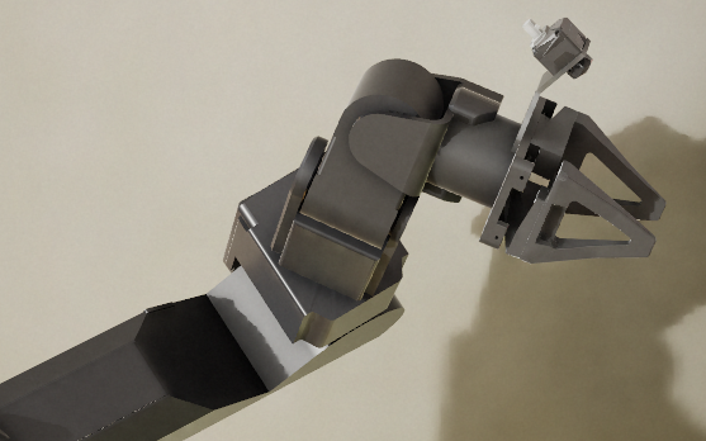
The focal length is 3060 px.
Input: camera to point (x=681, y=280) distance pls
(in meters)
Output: 2.46 meters
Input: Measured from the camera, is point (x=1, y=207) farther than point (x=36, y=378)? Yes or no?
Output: yes
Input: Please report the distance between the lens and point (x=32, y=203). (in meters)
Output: 2.47 meters
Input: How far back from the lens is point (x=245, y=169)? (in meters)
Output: 2.43 meters
